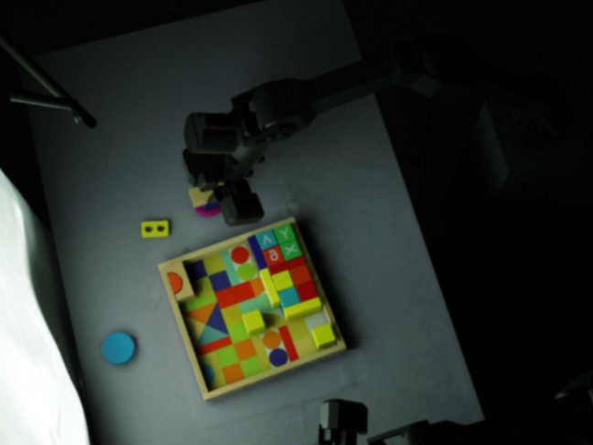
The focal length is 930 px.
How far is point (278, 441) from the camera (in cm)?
144.3
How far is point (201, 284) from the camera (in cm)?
151.6
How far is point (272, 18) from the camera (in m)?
1.676
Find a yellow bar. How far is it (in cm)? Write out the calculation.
Location: (296, 312)
Edges: (284, 314), (321, 302)
Size in the image = √((321 − 284)² + (314 − 302)²) = 39 px
Actual size ≈ 6.1 cm
Distance from the camera = focal length × actual size ÷ size in the image = 930 × 6.1 ÷ 39 = 145.5 cm
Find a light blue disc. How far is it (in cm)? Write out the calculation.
Location: (122, 346)
Edges: (102, 349), (135, 349)
Size in the image = 135 − 102 = 33 px
Actual size ≈ 5.2 cm
Distance from the camera = focal length × actual size ÷ size in the image = 930 × 5.2 ÷ 33 = 146.5 cm
